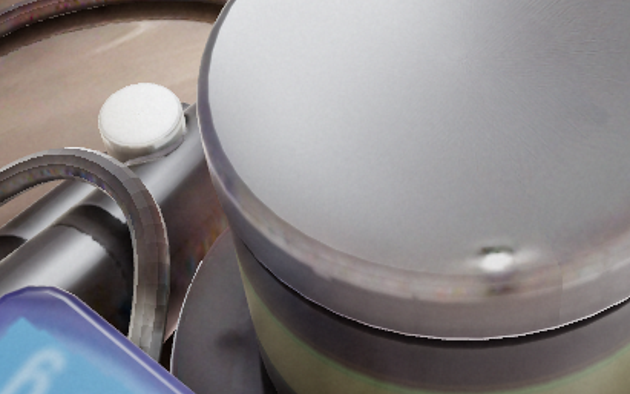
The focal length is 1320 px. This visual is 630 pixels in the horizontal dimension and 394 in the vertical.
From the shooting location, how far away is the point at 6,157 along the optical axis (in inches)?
14.12

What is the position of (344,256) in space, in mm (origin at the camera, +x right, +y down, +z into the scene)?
(4, 9, 190)

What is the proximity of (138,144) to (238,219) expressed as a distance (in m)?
0.11

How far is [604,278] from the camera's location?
0.19 m

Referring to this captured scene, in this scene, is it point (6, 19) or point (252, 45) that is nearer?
point (252, 45)

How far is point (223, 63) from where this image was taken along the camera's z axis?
0.21 meters

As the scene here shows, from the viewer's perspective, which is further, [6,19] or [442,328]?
[6,19]

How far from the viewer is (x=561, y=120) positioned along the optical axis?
201mm

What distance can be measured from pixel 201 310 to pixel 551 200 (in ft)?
0.32

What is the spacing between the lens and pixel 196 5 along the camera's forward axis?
387 millimetres

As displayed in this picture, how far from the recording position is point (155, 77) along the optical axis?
0.37 m

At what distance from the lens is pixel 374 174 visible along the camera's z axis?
0.20 m

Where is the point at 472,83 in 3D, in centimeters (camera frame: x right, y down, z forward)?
(2.5, -1.8, 20.7)

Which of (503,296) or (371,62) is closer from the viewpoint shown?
(503,296)

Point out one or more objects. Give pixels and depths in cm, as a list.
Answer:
- dark looping cord [86, 163]: 28.6 cm

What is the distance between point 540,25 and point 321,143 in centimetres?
4.2

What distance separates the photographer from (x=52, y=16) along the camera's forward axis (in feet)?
1.26

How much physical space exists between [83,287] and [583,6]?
0.408 ft
